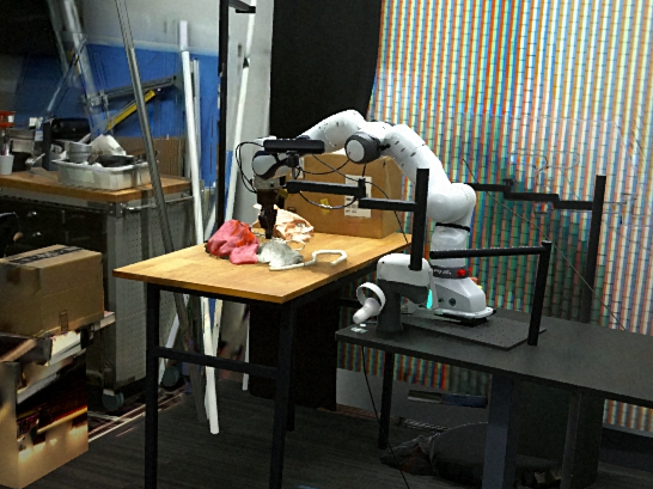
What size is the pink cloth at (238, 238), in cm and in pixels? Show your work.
True span: about 13.8 cm
Endpoints: (229, 259), (245, 223)
Span in the image = sqrt((245 - 229)^2 + (259 - 223)^2) = 39 px
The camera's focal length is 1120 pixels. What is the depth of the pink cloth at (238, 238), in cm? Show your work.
Depth = focal length * true span / span in the image = 1120 * 13.8 / 39 = 396.3 cm
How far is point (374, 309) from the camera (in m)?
3.37
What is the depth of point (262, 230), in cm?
430.6
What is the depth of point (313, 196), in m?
4.28
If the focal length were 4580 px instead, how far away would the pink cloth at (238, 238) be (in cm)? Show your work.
Depth = focal length * true span / span in the image = 4580 * 13.8 / 39 = 1620.6 cm
